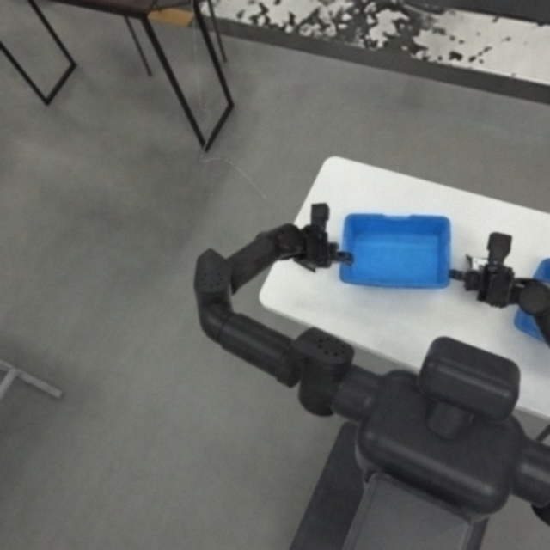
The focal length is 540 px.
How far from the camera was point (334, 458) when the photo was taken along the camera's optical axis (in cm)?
194.4

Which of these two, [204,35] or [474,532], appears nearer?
[474,532]

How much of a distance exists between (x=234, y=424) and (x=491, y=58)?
230.6 cm

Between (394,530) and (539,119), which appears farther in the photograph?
(539,119)

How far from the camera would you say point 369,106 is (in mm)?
2886

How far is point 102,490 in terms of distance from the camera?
230.4 centimetres

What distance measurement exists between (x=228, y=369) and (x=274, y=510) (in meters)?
0.620

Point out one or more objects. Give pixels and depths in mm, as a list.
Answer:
- high desk (126, 6): 2146 mm
- blue bin (426, 264): 1658 mm

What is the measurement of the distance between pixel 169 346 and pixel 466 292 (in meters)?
1.432

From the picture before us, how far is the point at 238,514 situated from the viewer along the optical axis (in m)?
2.170

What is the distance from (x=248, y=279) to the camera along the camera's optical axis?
123.4 centimetres

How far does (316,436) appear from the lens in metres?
2.240

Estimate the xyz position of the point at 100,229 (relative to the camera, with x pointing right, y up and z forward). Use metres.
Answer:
(-0.925, 0.240, 2.864)

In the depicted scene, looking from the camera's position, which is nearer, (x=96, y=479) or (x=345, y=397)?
(x=345, y=397)

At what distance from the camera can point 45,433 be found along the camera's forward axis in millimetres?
2453

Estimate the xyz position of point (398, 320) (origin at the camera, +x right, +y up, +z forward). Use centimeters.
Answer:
(36.7, -13.4, 160.4)

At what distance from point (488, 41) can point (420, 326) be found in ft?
6.829

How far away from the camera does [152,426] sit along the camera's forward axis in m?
2.379
